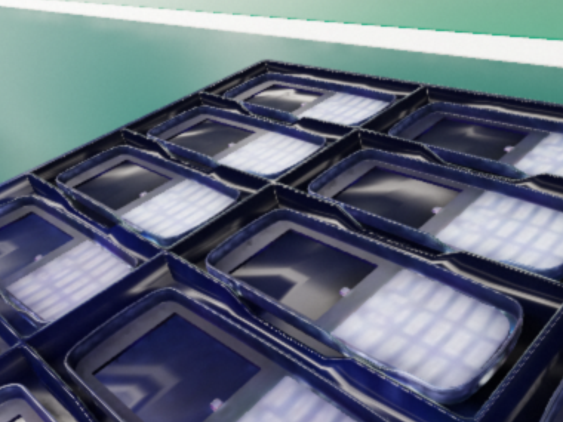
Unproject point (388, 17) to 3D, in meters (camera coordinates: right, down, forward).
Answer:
(0.100, -0.181, 0.542)

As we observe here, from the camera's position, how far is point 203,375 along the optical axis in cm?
19.7

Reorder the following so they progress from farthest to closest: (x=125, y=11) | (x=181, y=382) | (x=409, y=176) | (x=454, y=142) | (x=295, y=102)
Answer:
(x=125, y=11)
(x=295, y=102)
(x=454, y=142)
(x=409, y=176)
(x=181, y=382)

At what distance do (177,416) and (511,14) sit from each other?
446 mm

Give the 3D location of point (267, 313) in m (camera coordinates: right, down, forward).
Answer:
(-0.005, 0.039, 0.219)

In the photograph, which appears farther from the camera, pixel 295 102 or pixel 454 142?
pixel 295 102

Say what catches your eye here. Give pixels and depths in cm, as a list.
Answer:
- phone [414, 347]: 18.9 cm

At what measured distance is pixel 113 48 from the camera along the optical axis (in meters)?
0.623

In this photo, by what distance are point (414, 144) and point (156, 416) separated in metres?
0.181

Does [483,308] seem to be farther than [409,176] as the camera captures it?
No

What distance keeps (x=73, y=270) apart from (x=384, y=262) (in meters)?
0.138

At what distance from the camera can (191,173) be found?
0.315m

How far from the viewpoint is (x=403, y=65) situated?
1.430 feet

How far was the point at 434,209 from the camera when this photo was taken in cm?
25.7

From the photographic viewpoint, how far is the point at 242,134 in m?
0.363

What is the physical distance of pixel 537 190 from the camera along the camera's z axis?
24.7 cm

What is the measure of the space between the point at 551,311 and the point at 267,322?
97mm

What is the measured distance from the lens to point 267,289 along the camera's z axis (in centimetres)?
23.1
